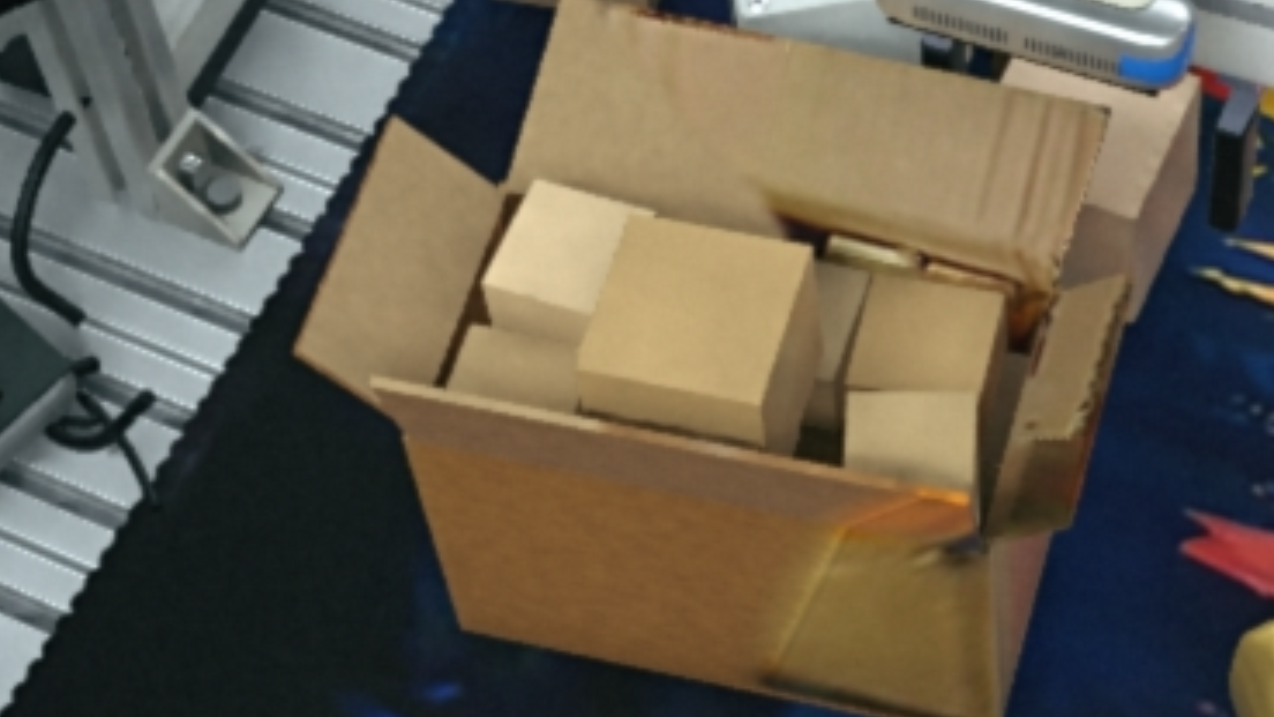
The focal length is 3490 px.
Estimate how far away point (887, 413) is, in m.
0.962
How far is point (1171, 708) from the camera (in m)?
1.037
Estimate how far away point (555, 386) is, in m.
0.982
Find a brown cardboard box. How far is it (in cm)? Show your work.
Position in the image: (673, 583)
Opposite edges: (325, 270), (1093, 433)
Size in the image = sqrt((1093 - 325)**2 + (433 - 270)**2) = 785 px
Real size ~ 21.9 cm
Distance from the camera = focal length * real size / size in the image = 3490 * 21.9 / 785 = 97.4 cm
